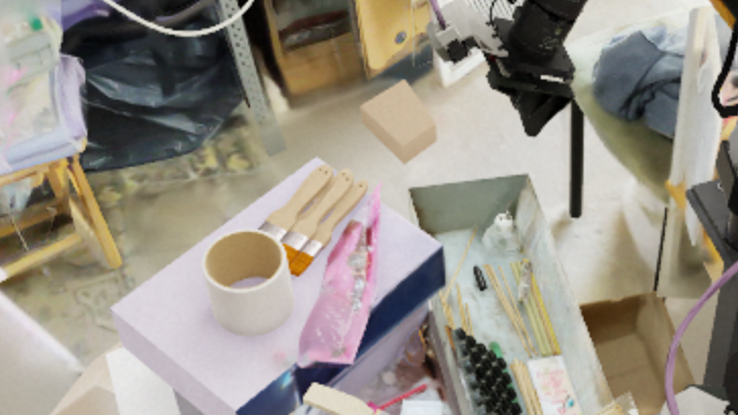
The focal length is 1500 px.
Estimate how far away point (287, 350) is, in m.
1.549
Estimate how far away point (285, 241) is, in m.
1.614
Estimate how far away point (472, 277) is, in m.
1.826
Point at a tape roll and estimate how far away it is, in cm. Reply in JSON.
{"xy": [242, 316], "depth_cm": 153.2}
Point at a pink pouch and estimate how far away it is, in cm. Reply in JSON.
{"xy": [326, 320], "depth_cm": 155.6}
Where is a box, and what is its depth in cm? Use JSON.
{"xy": [249, 395], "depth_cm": 151.6}
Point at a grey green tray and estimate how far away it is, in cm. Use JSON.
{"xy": [454, 216], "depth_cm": 184.5}
